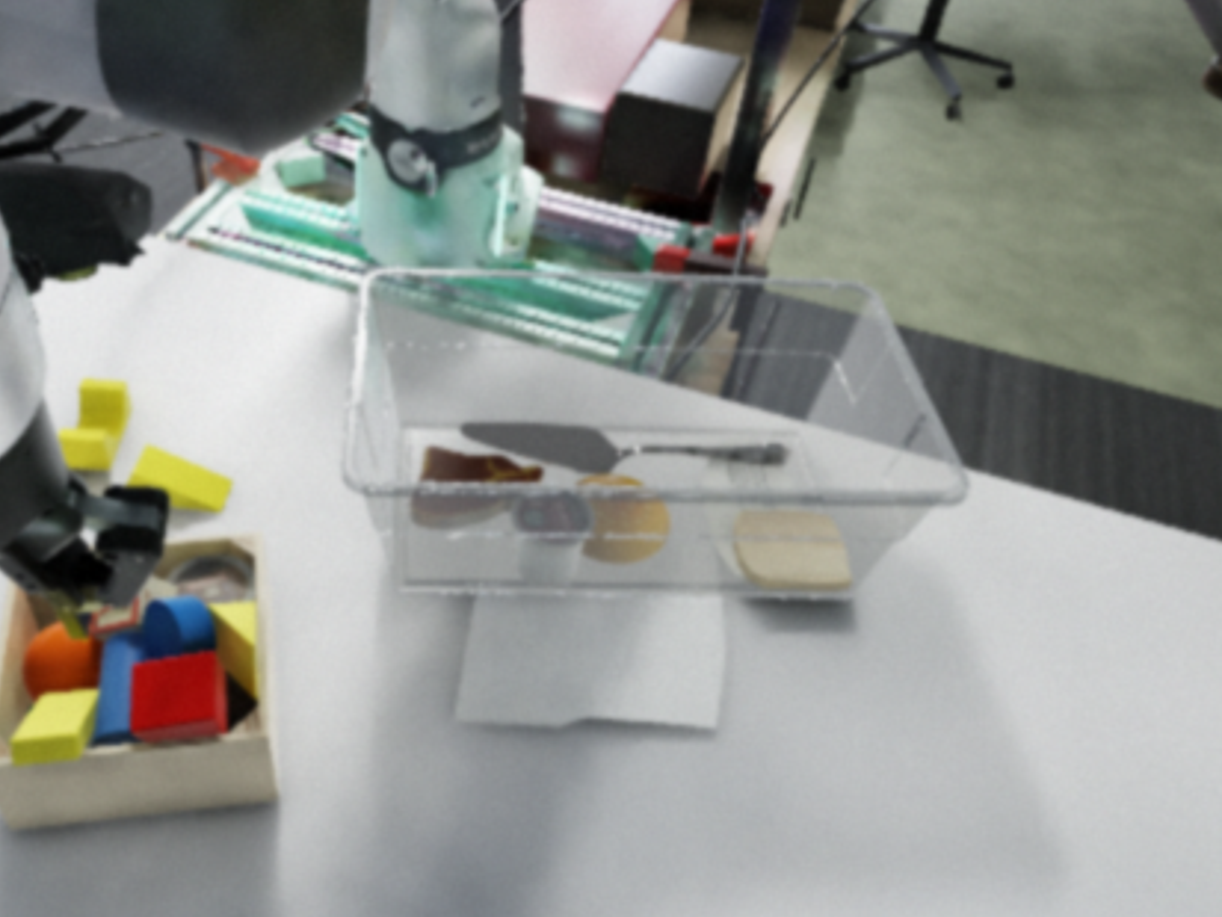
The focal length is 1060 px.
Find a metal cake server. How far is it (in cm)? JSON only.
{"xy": [525, 436], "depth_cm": 71.8}
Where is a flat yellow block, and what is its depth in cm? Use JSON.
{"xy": [39, 738], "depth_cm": 47.4}
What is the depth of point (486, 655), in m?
0.611
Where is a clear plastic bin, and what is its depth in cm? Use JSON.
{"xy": [616, 542], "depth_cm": 60.1}
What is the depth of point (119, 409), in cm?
72.0
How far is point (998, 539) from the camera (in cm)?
70.1
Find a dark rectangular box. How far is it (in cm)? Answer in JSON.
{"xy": [684, 110], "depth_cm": 112.2}
